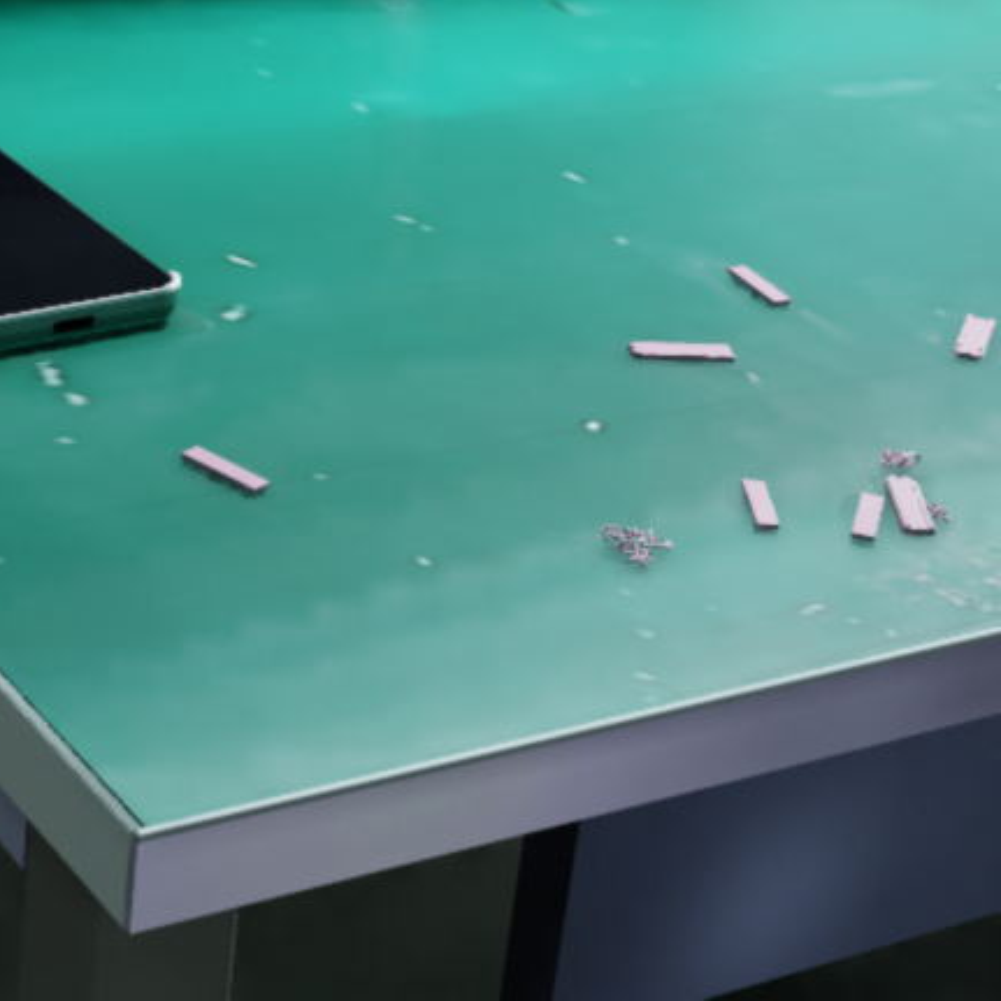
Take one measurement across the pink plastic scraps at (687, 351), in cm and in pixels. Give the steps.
Real size ≈ 3.2 cm
Opposite edges: (627, 350), (733, 353)
Size in the image = √((733 − 627)² + (353 − 350)²) = 106 px
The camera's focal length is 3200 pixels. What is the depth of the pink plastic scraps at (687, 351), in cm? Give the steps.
Depth = focal length × real size ÷ size in the image = 3200 × 3.2 ÷ 106 = 96.6 cm
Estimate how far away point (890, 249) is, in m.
1.059
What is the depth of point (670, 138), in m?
1.132
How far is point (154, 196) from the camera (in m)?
1.030
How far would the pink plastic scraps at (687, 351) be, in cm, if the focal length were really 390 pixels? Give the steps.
Depth = focal length × real size ÷ size in the image = 390 × 3.2 ÷ 106 = 11.8 cm
